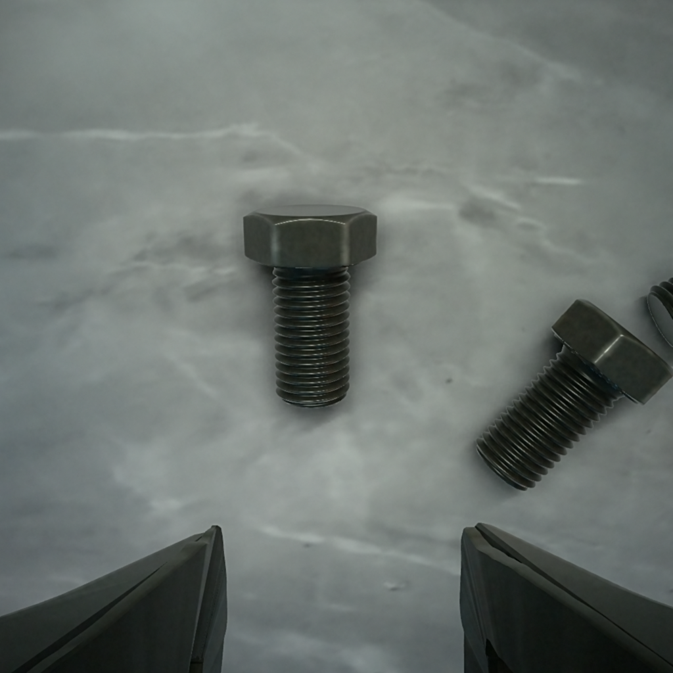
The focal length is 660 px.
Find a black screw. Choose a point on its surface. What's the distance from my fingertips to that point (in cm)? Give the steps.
Where the fingertips would meet: pixel (340, 583), depth ≈ 8.3 cm
Black screw: pixel (300, 231), depth ≈ 12.1 cm
Ahead = object depth - fingertip depth = 12.1 - 8.3 = 3.8 cm
Right of the fingertips ≈ -0.7 cm
Down from the fingertips ≈ -5.0 cm
Distance = sqrt(ahead^2 + right^2 + down^2) = sqrt(3.8^2 + (-0.7)^2 + (-5.0)^2) = 6.3 cm
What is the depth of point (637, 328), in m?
0.151
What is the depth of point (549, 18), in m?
0.140
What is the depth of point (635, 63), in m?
0.142
